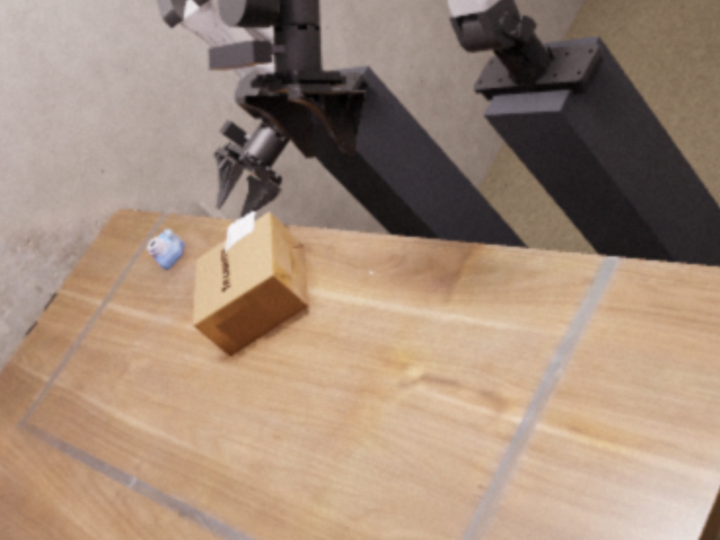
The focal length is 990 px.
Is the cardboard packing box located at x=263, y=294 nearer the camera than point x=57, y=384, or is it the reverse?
The cardboard packing box located at x=263, y=294

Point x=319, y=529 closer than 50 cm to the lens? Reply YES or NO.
NO

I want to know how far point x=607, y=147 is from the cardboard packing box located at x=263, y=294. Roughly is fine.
54 cm

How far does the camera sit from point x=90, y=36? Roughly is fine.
204 cm

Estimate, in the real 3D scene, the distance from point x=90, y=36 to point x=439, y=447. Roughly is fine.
131 cm

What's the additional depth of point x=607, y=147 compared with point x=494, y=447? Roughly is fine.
35 cm

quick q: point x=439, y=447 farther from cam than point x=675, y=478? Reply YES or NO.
YES

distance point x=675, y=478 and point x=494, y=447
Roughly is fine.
21 cm

